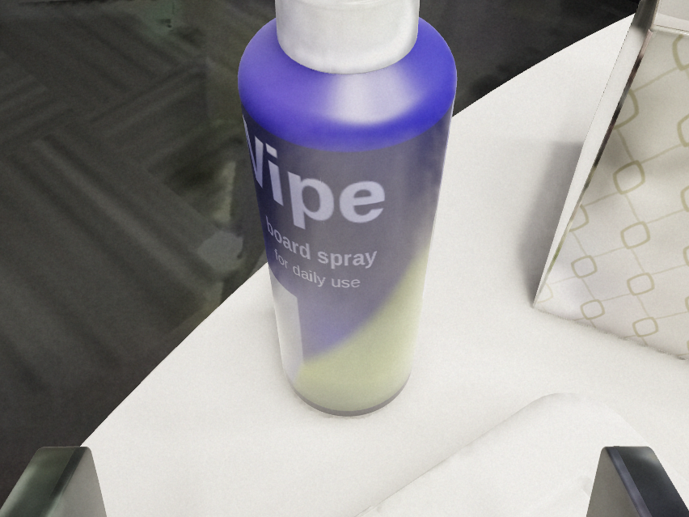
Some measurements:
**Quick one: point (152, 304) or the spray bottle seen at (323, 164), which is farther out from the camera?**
Point (152, 304).

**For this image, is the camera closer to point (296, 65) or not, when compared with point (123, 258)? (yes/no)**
Yes.

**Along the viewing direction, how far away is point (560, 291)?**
Approx. 25.0 centimetres.

